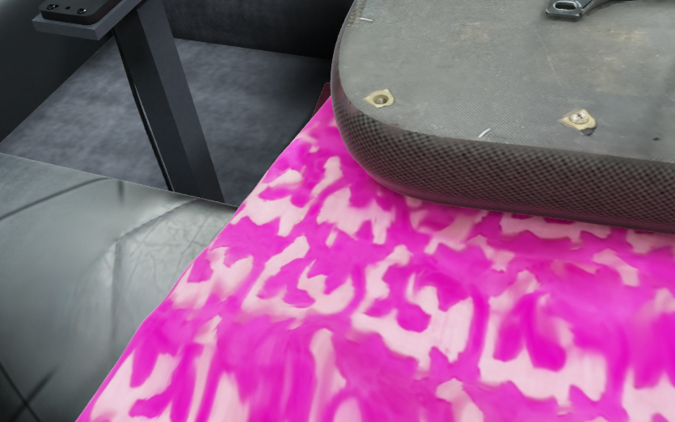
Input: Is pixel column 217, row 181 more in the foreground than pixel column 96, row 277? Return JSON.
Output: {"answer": false}
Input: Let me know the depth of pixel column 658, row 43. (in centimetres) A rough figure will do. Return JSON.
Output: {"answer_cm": 51}
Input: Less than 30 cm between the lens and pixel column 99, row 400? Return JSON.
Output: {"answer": false}
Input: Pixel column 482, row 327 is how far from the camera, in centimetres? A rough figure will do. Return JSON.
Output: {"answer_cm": 44}
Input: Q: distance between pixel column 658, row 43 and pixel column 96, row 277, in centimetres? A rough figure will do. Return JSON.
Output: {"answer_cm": 41}
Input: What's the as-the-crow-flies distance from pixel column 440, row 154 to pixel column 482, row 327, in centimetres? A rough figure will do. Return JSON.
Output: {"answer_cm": 10}
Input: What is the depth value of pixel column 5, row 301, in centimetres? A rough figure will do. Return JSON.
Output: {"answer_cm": 56}
